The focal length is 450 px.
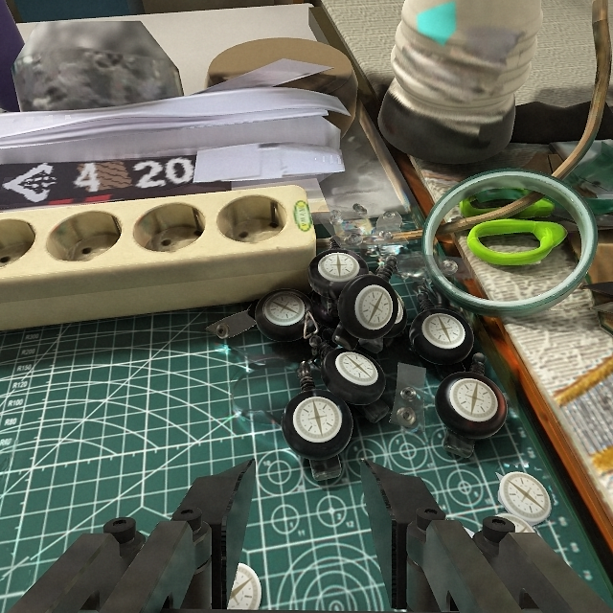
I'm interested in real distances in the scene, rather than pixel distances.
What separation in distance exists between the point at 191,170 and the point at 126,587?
10.37 inches

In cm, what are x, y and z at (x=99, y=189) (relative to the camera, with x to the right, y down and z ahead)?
(-12.9, -7.3, 28.2)

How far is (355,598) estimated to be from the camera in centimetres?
17.6

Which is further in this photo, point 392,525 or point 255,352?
point 255,352

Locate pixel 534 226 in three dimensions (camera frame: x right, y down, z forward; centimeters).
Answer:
(13.0, -4.5, 25.8)

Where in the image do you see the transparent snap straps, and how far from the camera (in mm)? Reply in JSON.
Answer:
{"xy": [354, 237], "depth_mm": 238}

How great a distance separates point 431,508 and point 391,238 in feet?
0.546

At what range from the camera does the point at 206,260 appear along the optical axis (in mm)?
234

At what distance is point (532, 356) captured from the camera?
0.220 m

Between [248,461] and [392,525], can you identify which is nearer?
[392,525]

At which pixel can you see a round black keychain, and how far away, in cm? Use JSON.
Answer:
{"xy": [311, 412], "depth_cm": 20.5}

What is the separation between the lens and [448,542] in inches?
3.10

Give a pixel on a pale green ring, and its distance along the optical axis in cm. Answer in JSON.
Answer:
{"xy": [493, 306], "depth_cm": 23.1}

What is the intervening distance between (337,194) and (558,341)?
0.178 m

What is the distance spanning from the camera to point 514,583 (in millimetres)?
79

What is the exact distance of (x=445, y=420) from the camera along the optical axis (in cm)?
20.9

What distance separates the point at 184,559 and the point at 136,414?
0.500ft

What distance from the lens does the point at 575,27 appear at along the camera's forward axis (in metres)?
0.461

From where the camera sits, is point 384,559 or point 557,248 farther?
point 557,248

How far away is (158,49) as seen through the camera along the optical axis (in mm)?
316
